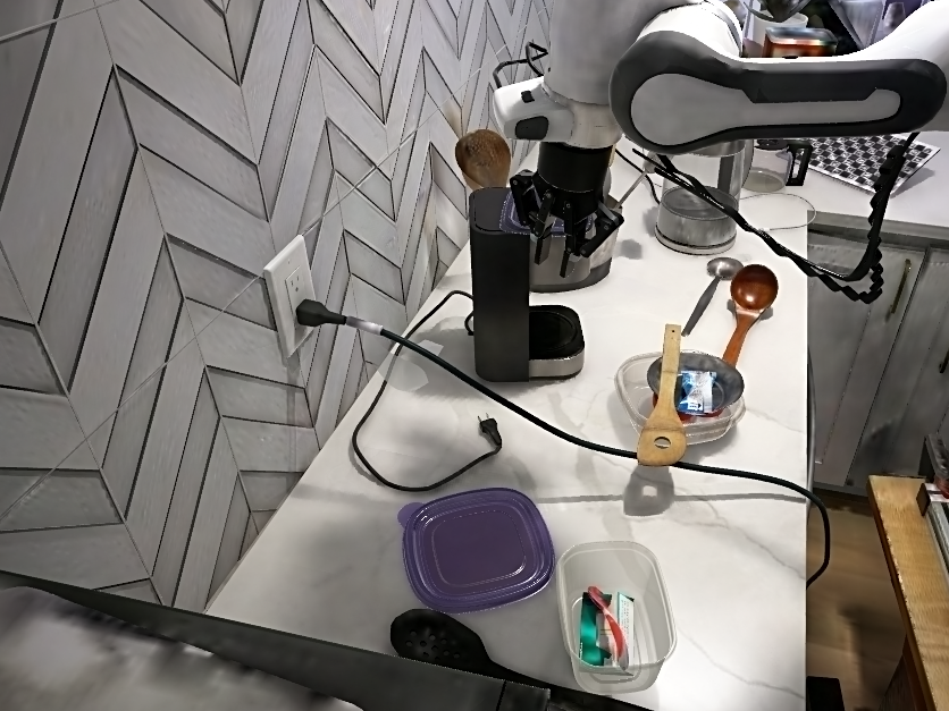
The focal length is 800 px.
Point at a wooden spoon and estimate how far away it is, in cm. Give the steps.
Pixel: (480, 151)
Edges: (455, 158), (510, 158)
Span in the image = 510 − 455 = 55 px
Real span ≈ 8.5 cm
Distance from the camera = focal length × real span / span in the image = 800 × 8.5 / 55 = 123.6 cm
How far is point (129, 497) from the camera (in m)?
0.719
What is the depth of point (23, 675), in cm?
42.1
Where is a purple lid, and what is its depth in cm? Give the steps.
Pixel: (502, 528)
Edges: (404, 565), (550, 535)
Span in the image = √((550 − 404)² + (565 − 535)²) = 149 px
Real span ≈ 17.2 cm
Distance from the camera = focal length × real span / span in the image = 800 × 17.2 / 149 = 92.3 cm
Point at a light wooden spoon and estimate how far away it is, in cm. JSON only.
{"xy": [654, 429], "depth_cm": 101.1}
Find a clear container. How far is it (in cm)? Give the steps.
Pixel: (602, 563)
Edges: (603, 541), (629, 692)
Span in the image = √((629 − 603)² + (692 − 541)²) = 153 px
Real span ≈ 15.5 cm
Distance from the camera = focal length × real span / span in the image = 800 × 15.5 / 153 = 81.0 cm
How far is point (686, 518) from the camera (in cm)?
98.6
